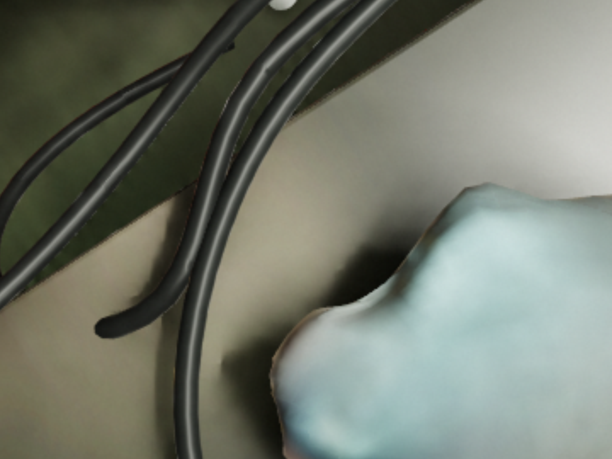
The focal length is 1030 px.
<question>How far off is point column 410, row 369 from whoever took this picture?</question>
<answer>161mm</answer>
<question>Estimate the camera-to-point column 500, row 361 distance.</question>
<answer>160mm</answer>
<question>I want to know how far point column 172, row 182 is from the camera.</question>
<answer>965mm</answer>
